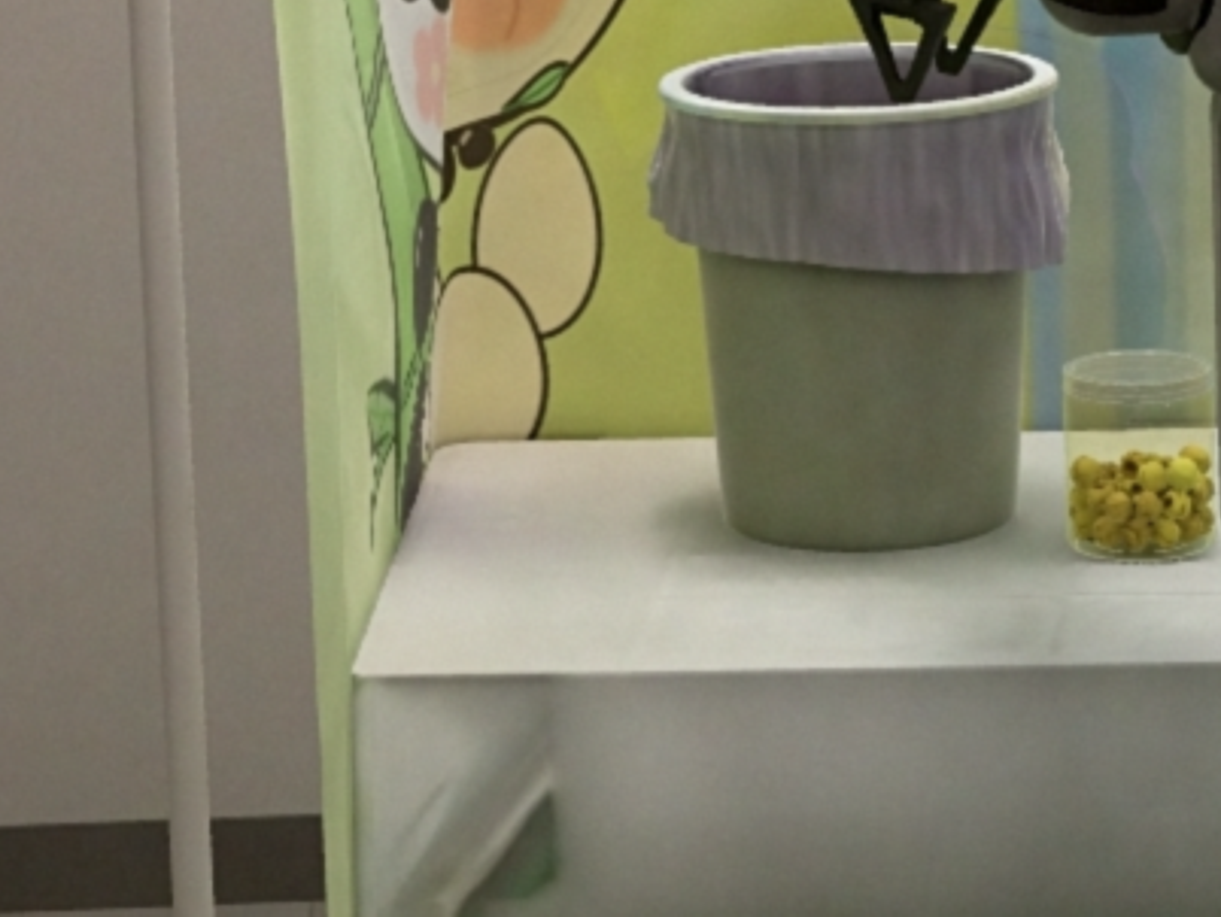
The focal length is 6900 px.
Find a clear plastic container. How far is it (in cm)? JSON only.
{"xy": [1104, 384], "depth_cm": 449.2}
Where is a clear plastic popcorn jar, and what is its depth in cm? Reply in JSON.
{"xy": [1161, 475], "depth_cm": 449.7}
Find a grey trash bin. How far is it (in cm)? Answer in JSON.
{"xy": [885, 453], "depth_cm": 454.2}
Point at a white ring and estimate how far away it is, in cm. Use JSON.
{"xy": [675, 86], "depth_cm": 459.0}
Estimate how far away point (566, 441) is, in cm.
489.2
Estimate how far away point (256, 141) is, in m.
6.188
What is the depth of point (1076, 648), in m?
4.312
